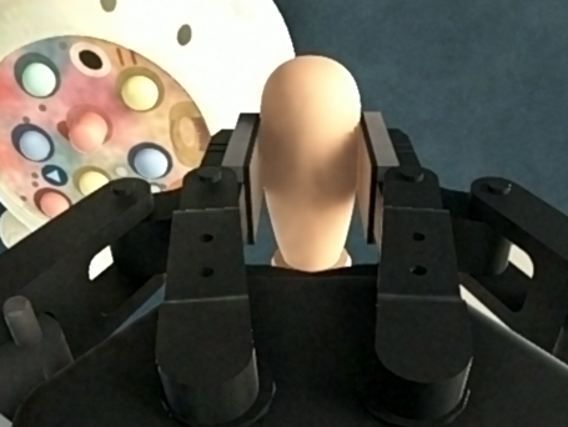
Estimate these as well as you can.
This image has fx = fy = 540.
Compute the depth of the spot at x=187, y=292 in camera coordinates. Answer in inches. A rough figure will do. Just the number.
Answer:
3
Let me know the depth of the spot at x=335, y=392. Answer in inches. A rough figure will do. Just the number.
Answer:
3
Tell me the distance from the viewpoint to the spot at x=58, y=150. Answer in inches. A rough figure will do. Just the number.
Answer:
11
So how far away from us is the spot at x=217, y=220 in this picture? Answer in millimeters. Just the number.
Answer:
92
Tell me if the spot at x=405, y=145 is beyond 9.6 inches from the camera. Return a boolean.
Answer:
False
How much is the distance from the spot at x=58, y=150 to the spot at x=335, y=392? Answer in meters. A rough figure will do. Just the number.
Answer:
0.25
